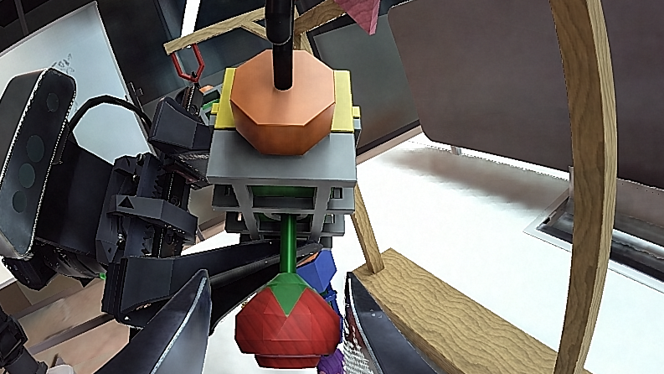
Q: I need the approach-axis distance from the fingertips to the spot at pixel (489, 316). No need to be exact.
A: 0.11m
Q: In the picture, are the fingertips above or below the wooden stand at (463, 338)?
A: above
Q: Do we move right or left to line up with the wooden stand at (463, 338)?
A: right
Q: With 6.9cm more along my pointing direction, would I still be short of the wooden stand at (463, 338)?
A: yes
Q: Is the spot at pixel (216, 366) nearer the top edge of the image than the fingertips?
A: no
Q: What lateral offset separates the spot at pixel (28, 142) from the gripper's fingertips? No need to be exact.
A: left 0.09m
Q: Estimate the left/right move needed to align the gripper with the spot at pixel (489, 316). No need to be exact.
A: right 0.19m
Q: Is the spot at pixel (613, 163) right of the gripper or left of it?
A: right
